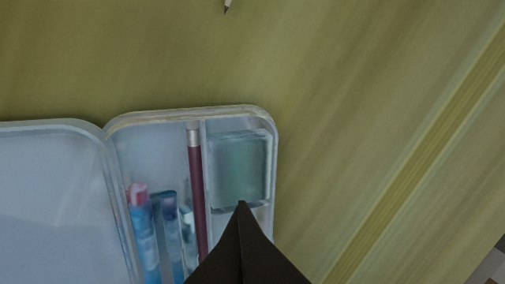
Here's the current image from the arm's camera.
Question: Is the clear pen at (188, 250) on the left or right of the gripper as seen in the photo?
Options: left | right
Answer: left

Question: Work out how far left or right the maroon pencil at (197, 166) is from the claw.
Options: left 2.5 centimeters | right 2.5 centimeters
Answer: left 2.5 centimeters

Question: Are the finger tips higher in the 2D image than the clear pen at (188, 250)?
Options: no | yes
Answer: yes

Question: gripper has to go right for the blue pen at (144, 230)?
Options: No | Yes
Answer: No

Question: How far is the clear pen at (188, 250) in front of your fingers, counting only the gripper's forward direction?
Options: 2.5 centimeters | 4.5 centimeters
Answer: 2.5 centimeters

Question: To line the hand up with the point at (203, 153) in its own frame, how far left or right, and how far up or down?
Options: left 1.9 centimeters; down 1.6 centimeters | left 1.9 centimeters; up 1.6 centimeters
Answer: left 1.9 centimeters; up 1.6 centimeters

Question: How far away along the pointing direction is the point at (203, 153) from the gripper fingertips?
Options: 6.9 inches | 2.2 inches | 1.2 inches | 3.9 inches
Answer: 1.2 inches

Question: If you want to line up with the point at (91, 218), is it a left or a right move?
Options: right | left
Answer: left

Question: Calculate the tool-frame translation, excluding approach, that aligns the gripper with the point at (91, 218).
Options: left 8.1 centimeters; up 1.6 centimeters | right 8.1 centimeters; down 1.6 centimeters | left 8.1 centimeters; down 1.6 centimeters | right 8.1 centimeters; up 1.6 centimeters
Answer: left 8.1 centimeters; down 1.6 centimeters

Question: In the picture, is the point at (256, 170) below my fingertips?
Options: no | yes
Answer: no

